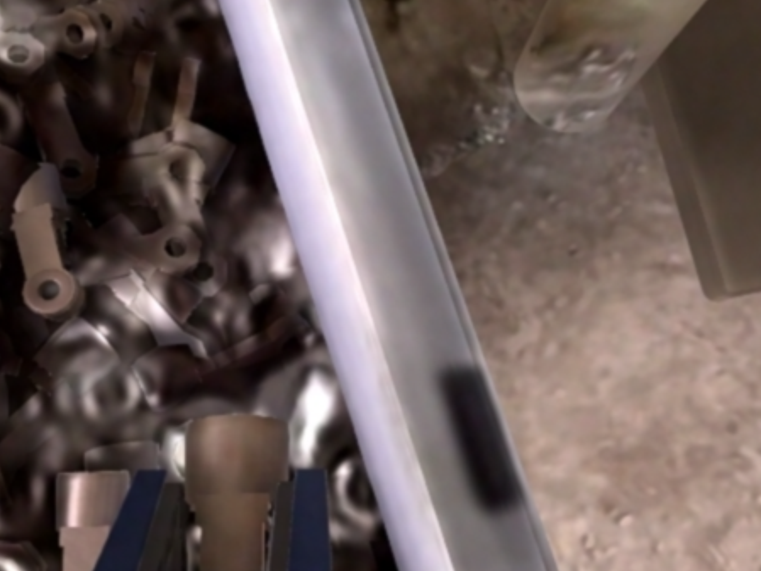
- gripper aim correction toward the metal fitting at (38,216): 2.0 in to the left; 0.6 in up
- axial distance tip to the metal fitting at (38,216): 3.7 in
